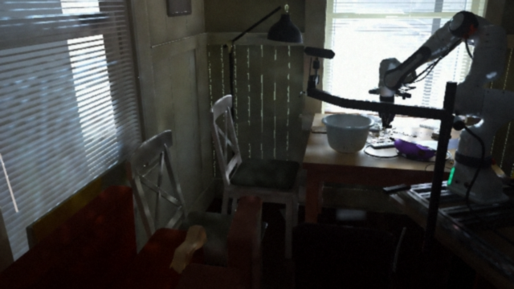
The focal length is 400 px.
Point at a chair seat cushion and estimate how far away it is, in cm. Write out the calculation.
Pixel: (261, 176)
Edges: (235, 171), (296, 175)
Span in pixels = √((296 - 235)² + (175 - 171)²) = 61 px
Physical span ≈ 37.4 cm
Distance = focal length × physical span / span in pixels = 400 × 37.4 / 61 = 245.2 cm
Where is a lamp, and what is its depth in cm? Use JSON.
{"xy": [286, 31], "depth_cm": 242.3}
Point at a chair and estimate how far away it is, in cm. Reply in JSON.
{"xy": [283, 196], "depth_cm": 233.2}
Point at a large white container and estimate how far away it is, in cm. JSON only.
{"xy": [352, 123], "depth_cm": 216.8}
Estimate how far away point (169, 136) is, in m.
1.922
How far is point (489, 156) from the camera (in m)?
1.507
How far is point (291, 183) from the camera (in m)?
2.332
